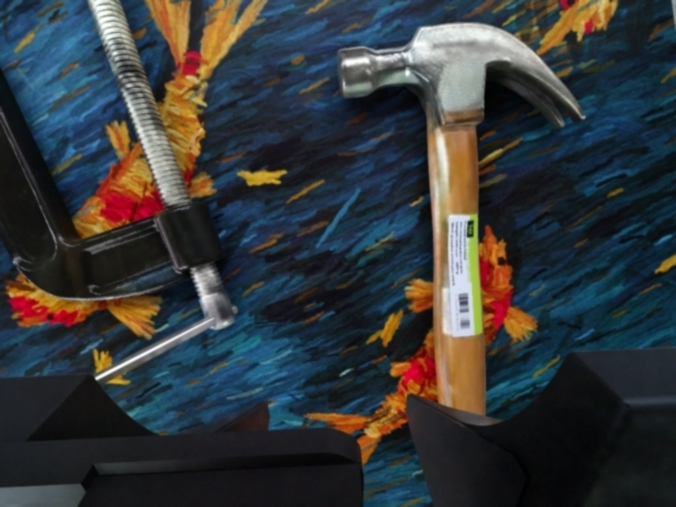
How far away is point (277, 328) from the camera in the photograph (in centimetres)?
22.7

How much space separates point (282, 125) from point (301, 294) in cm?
11.2

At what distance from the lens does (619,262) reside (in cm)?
21.6

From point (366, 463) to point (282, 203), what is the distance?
201mm

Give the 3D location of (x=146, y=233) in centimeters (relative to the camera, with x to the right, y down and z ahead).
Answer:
(-12.0, -1.2, 20.2)

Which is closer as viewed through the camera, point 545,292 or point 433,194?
point 433,194

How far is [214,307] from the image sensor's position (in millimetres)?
203

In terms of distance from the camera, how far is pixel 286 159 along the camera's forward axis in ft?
0.690

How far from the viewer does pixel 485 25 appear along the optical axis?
6.81 inches

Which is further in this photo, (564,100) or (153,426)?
(153,426)

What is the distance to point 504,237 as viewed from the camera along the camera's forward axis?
215 millimetres

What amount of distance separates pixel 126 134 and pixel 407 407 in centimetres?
23.4

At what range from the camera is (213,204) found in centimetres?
21.5

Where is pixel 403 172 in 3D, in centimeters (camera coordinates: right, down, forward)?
(4.3, -5.3, 21.0)

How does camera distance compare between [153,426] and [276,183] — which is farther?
[153,426]

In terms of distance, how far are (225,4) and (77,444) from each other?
240 millimetres

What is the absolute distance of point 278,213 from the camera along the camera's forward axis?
21.5 centimetres
